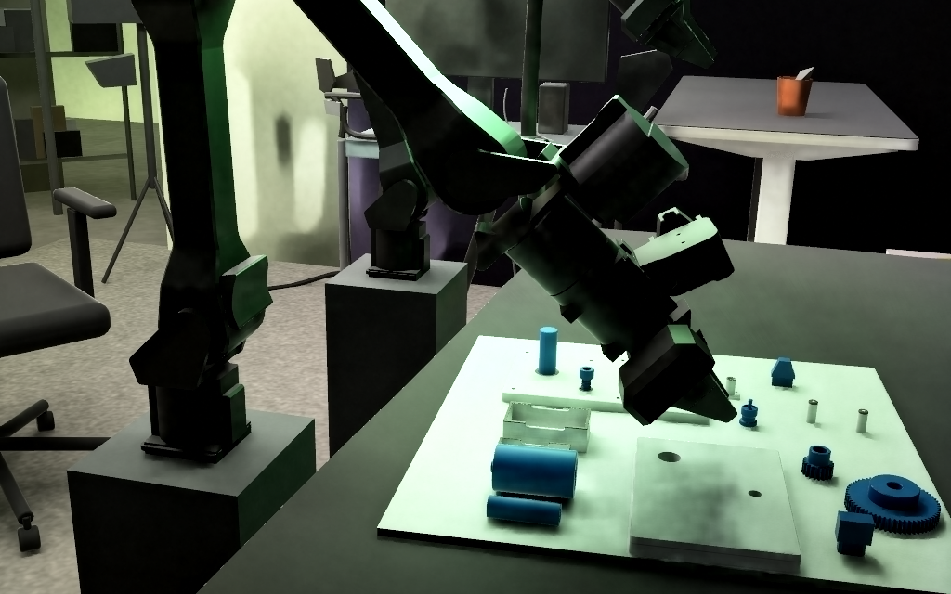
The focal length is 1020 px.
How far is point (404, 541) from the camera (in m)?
0.677
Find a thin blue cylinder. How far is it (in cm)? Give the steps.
Position in the image: (497, 503)
Opposite edges: (486, 505), (560, 514)
Apparent size = √((560 - 486)² + (514 - 505)²) = 75 px
Physical size ≈ 5.0 cm
Depth = focal length · physical size / apparent size = 1020 · 5.0 / 75 = 68.0 cm
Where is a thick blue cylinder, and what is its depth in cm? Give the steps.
Position in the image: (540, 477)
Opposite edges: (490, 467), (576, 474)
Apparent size = √((576 - 490)² + (474 - 467)²) = 86 px
Physical size ≈ 6.0 cm
Depth = focal length · physical size / apparent size = 1020 · 6.0 / 86 = 71.2 cm
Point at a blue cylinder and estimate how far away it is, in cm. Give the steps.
Position in the image: (544, 366)
Opposite edges: (546, 374), (549, 326)
Apparent size = √((549 - 546)² + (374 - 326)²) = 48 px
Physical size ≈ 4.3 cm
Depth = focal length · physical size / apparent size = 1020 · 4.3 / 48 = 91.4 cm
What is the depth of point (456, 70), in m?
2.398
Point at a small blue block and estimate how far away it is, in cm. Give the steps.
Position in the image: (860, 524)
Opposite edges: (851, 555), (856, 513)
Apparent size = √((856 - 851)² + (555 - 513)²) = 42 px
Physical size ≈ 2.8 cm
Depth = focal length · physical size / apparent size = 1020 · 2.8 / 42 = 68.0 cm
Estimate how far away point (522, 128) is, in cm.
146.1
